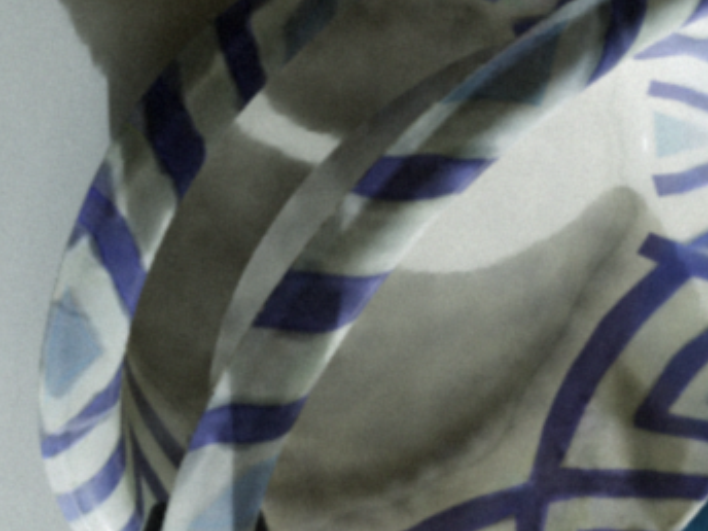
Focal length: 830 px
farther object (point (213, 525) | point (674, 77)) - Point (674, 77)
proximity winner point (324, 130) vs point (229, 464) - Point (229, 464)
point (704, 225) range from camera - 17.6cm
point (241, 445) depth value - 8.1cm
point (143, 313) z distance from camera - 15.2cm
